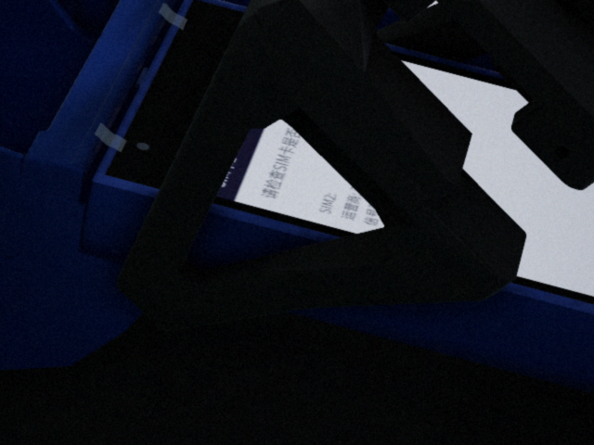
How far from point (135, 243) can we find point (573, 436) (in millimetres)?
103

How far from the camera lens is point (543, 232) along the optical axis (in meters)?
0.49

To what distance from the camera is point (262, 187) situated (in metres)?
0.48

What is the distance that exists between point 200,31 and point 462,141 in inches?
4.02

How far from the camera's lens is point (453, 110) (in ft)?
1.71

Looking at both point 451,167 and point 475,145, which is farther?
point 475,145

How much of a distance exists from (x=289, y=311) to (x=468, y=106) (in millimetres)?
76

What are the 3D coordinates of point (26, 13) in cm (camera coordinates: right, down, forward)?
(-5.9, -4.6, 54.2)

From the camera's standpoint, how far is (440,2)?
16.82 inches

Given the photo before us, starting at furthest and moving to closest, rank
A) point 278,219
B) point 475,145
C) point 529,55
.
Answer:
point 475,145 → point 278,219 → point 529,55

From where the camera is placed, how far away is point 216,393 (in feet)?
1.71

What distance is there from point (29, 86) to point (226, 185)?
0.09m

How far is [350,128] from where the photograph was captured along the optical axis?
0.43 meters

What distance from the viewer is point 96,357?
533 mm

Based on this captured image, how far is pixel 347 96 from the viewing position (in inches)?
16.78

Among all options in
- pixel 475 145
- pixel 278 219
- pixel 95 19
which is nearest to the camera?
pixel 278 219

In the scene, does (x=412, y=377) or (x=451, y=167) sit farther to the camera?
(x=412, y=377)

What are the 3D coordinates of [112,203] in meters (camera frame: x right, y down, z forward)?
(-0.035, -0.004, 0.477)

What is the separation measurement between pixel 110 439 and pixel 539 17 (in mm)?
133

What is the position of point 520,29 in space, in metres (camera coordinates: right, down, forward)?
(0.039, -0.034, 0.431)

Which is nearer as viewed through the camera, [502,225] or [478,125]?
[502,225]

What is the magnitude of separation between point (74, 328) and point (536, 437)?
0.320 ft

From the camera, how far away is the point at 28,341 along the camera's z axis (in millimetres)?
503
